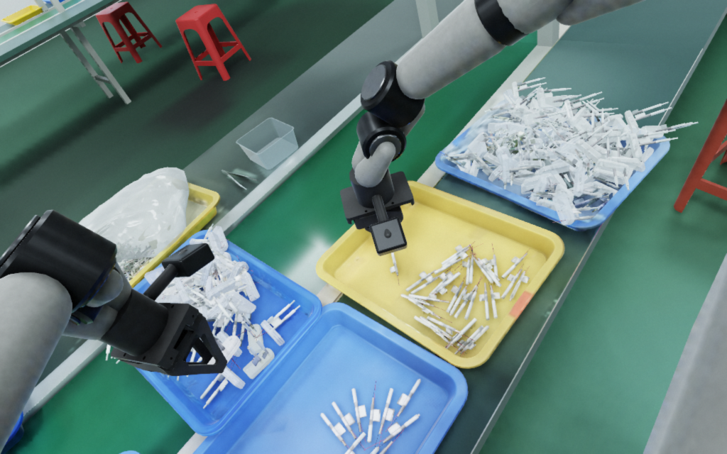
So which is further, the red stool @ (697, 172) or the blue tray @ (362, 345)?
the red stool
From this vantage point, how far off is the translucent plastic bag @ (144, 209)?
90.9 cm
Which has the larger distance to the camera, the spot at (325, 142) or the spot at (149, 391)?
the spot at (325, 142)
How big is the depth gap between the clear plastic bin @ (274, 135) and the spot at (192, 228)?
21.7 cm
does the spot at (336, 79) exceed 200 cm in distance from the camera
no
Distance from the translucent plastic bag @ (144, 209) to the clear plastic bin @ (274, 135)?
37.8 cm
